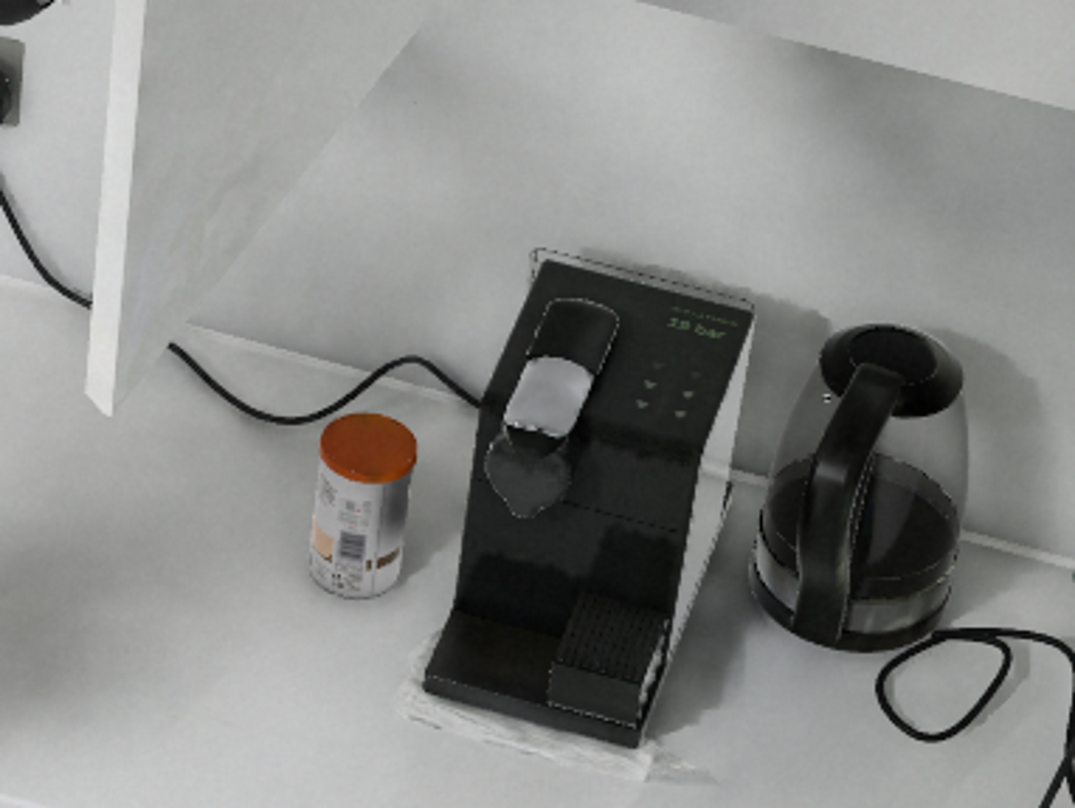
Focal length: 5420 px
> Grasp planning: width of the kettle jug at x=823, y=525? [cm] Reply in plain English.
Approximately 15 centimetres.
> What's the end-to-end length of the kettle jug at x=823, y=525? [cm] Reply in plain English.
Roughly 25 centimetres.
